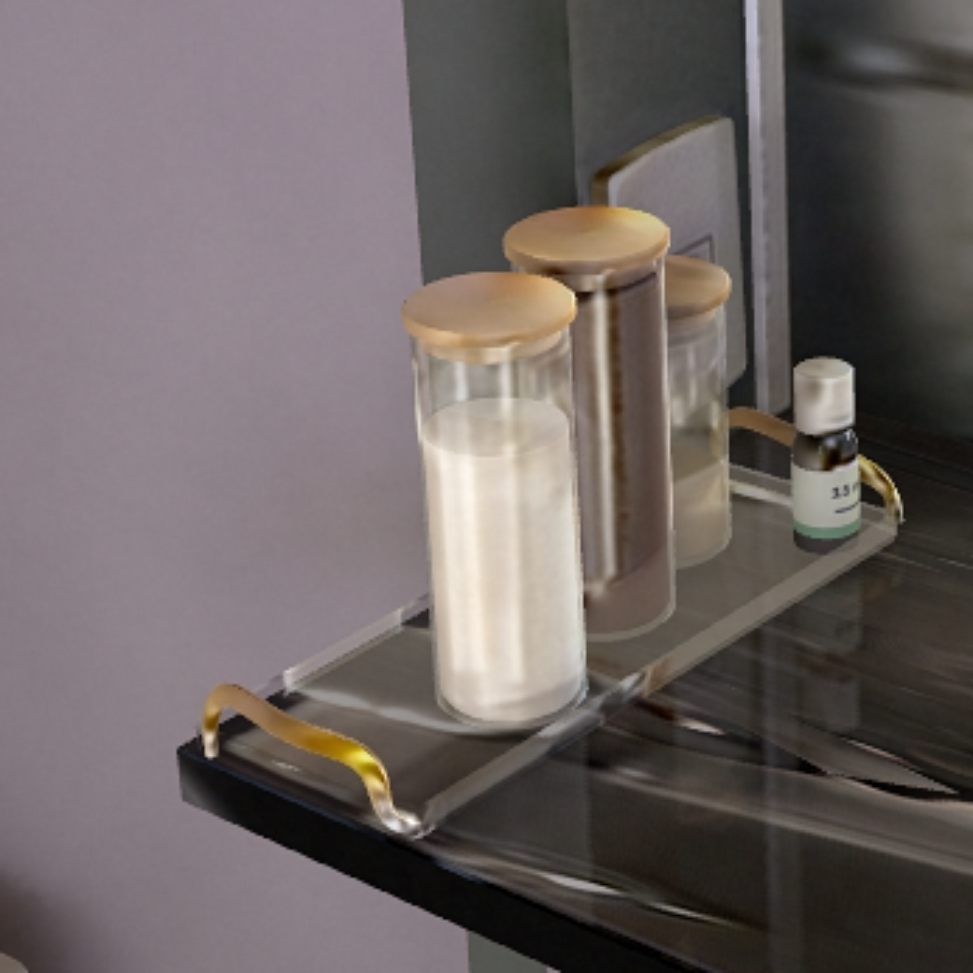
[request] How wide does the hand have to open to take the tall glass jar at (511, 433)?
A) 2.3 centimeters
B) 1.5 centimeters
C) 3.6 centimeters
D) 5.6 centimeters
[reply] D) 5.6 centimeters
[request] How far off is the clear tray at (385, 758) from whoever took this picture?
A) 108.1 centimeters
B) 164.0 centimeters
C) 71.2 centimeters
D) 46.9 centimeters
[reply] A) 108.1 centimeters
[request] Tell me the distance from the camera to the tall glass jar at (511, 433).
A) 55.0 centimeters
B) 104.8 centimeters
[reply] B) 104.8 centimeters
